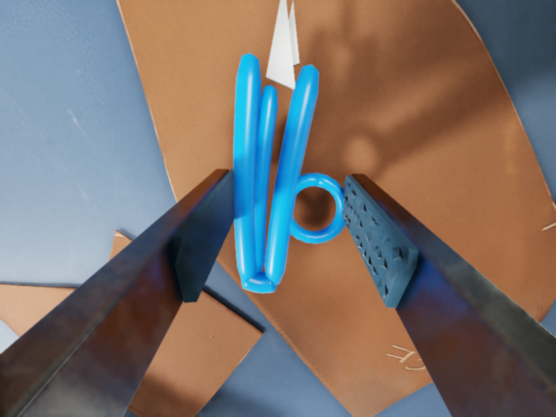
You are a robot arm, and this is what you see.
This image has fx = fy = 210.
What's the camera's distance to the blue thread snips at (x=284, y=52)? 0.079 m, roughly.
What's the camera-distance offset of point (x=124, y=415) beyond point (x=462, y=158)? That's about 0.051 m.
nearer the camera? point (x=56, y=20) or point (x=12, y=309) Point (x=56, y=20), I think.
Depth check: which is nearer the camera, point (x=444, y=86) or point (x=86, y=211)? Point (x=444, y=86).
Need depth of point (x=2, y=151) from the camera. 0.126 m from the camera.
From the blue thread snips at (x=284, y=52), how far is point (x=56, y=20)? ~0.131 m
